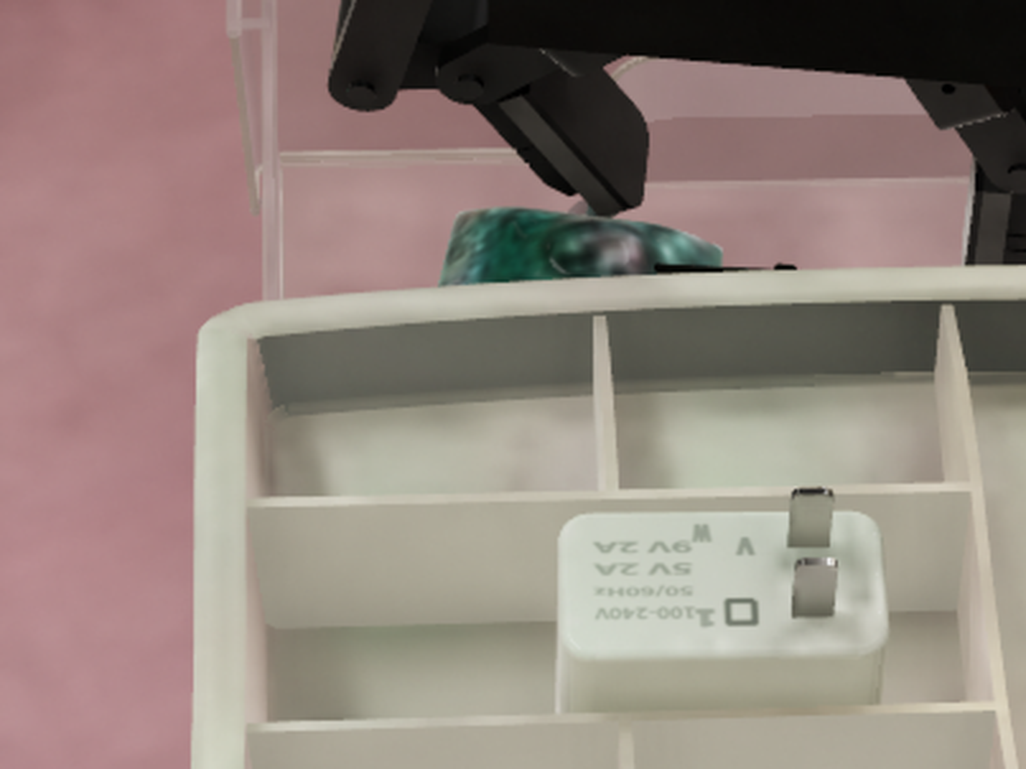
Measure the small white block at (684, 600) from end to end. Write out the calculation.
Actual size ≈ 4.9 cm
Endpoints: (557, 604), (885, 594)
Apparent size = √((885 - 557)² + (604 - 594)²) = 328 px
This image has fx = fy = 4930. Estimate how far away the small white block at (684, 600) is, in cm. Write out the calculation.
Distance from the camera = focal length × actual size / apparent size = 4930 × 4.9 / 328 = 73.6 cm
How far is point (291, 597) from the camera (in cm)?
78.3
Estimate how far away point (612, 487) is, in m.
0.772
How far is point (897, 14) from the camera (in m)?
0.729
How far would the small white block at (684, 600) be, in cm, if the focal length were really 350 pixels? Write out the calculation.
Distance from the camera = focal length × actual size / apparent size = 350 × 4.9 / 328 = 5.2 cm
